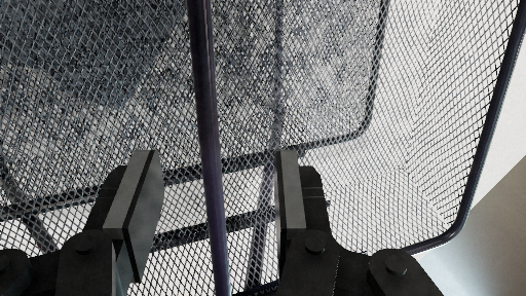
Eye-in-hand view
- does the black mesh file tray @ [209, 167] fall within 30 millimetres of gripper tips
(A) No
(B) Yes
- (B) Yes
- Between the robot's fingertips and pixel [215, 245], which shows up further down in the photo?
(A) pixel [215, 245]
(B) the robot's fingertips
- (A) pixel [215, 245]
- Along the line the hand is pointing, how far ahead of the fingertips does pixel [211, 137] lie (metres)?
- 0.013 metres
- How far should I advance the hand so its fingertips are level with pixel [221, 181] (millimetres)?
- 14 millimetres
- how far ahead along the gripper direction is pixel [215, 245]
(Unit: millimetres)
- 10 millimetres
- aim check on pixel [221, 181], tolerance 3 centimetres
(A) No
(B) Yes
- (B) Yes
